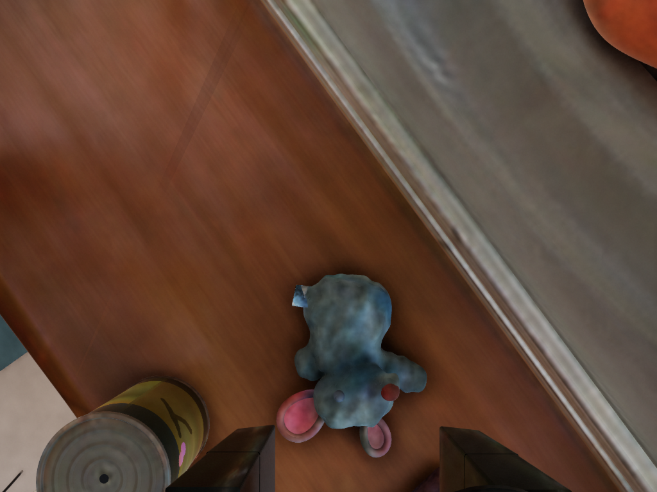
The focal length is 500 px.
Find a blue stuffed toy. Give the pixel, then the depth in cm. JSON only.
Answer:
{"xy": [363, 381], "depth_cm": 19.5}

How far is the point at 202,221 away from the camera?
22.3cm

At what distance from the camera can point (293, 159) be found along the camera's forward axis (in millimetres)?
225

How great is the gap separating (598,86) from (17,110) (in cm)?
23.1

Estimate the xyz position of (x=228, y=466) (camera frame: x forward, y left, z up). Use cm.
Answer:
(11.4, 2.3, -5.0)

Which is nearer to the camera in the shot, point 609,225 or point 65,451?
point 609,225

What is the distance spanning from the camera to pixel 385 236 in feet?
0.735

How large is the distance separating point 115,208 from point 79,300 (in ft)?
0.143

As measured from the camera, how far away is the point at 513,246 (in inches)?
6.55

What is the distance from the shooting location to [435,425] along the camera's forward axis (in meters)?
0.220

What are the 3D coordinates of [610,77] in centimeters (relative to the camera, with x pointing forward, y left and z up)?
(12.6, -7.1, 4.3)

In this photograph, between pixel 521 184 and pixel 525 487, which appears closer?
pixel 525 487

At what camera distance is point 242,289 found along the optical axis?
222 mm

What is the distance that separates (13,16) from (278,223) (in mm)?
153

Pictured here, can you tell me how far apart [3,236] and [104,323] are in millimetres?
60

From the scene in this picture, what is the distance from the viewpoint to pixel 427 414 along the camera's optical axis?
0.221 meters

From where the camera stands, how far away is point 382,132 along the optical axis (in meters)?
0.189

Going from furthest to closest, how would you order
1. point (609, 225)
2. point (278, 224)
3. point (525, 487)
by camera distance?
point (278, 224), point (609, 225), point (525, 487)
